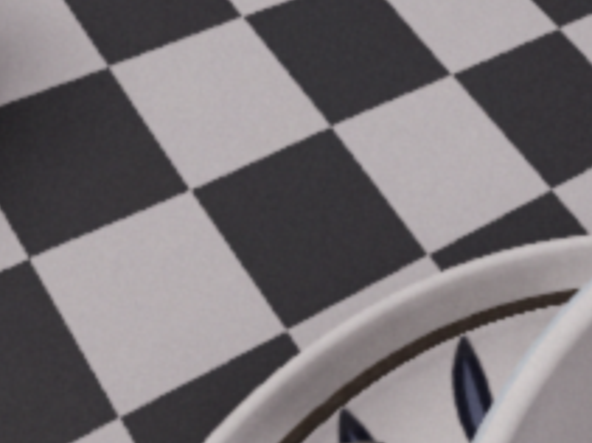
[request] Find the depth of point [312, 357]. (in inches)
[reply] 7.9 in
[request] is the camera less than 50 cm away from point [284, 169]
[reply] yes
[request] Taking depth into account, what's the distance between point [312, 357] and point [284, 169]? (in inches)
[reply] 3.6 in
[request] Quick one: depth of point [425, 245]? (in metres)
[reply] 0.274 m
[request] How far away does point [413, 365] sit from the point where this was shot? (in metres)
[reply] 0.193 m
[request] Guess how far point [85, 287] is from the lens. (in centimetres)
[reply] 26.3 cm
